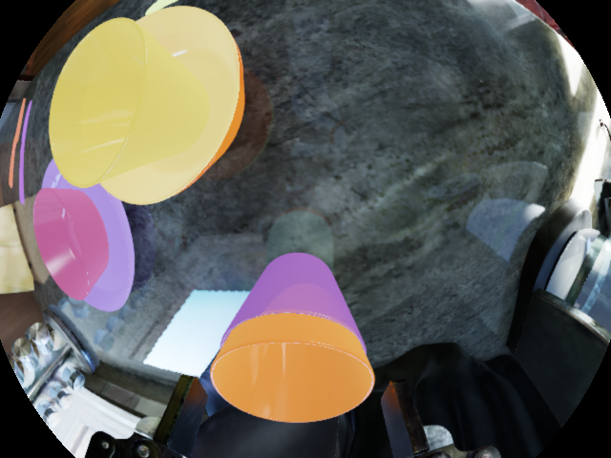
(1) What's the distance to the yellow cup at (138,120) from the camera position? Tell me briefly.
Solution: It's about 2.2 inches away.
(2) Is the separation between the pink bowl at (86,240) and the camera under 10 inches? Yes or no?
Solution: yes
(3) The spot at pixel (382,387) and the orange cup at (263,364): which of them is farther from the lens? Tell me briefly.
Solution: The more distant is the spot at pixel (382,387).
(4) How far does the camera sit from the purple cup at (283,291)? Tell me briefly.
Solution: I'd say 4.1 inches.
